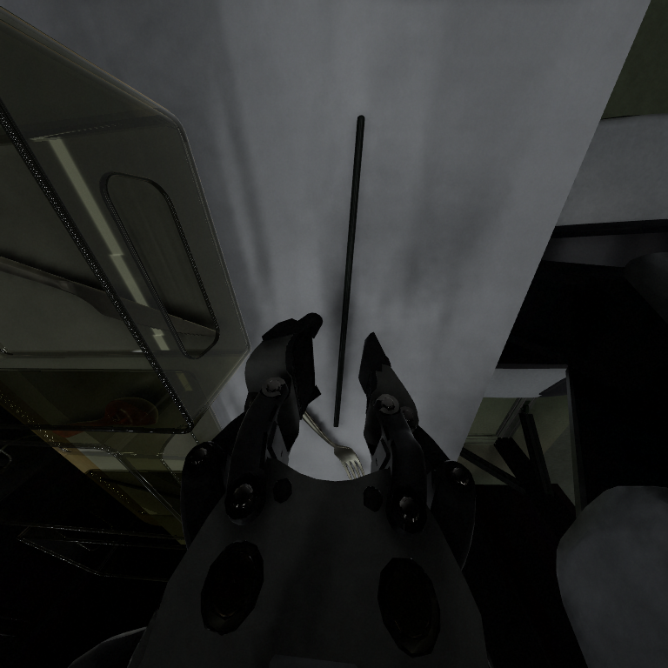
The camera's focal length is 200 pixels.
Where along the depth axis is the silver fork located at 349,454, counting from the camera?
Answer: 24.0 centimetres.
Where along the depth axis is the table knife located at 43,278, counting from the camera?
Answer: 14.7 centimetres.
Where along the depth axis is pixel 178,611, counting from the camera?
Answer: 4.2 centimetres.
Where along the depth axis is pixel 492,256, counting from the camera?
Answer: 12.5 centimetres.
Where along the depth axis is pixel 604,254, counting from the camera?
Answer: 47.7 centimetres.
Where along the depth axis is pixel 317,315, counting from the camera?
Answer: 9.8 centimetres.
Estimate the camera's range to pixel 379,122.
Answer: 10.0 centimetres.
